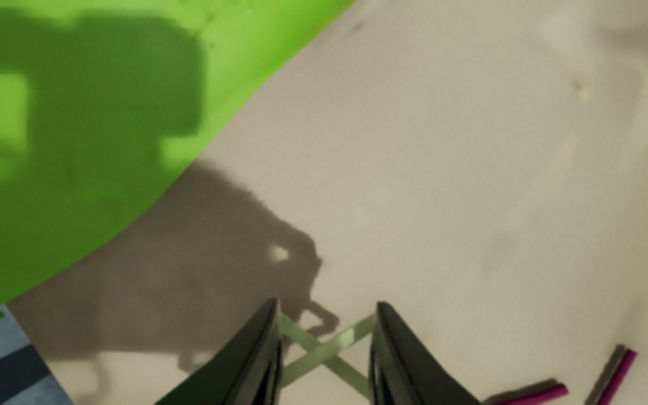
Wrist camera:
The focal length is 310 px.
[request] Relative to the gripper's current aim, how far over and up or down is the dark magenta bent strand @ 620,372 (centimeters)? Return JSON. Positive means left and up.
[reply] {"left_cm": -12.5, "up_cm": -4.7}
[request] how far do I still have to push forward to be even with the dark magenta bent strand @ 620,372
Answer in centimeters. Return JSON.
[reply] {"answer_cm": 1.8}
